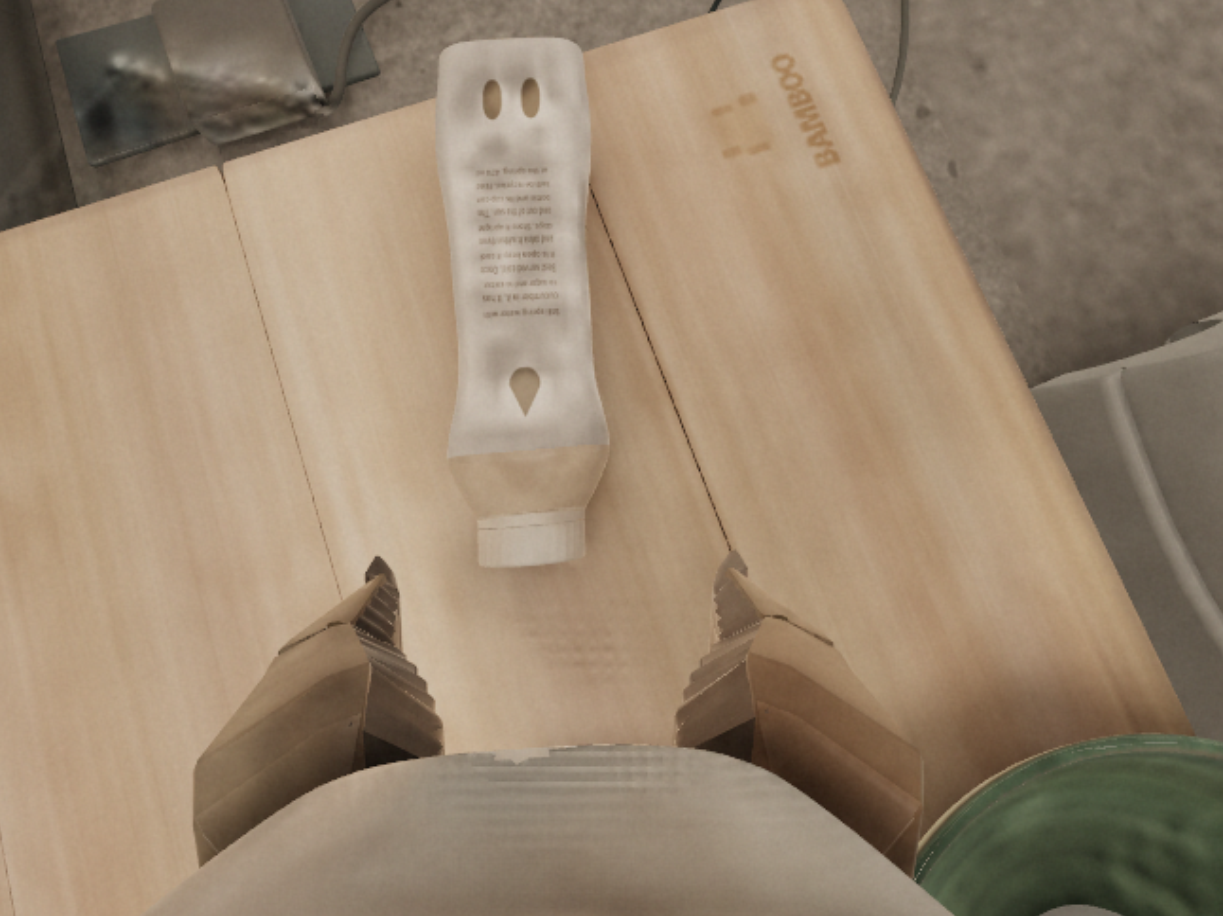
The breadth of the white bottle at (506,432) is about 4.9 cm.
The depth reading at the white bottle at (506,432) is 22.3 cm.
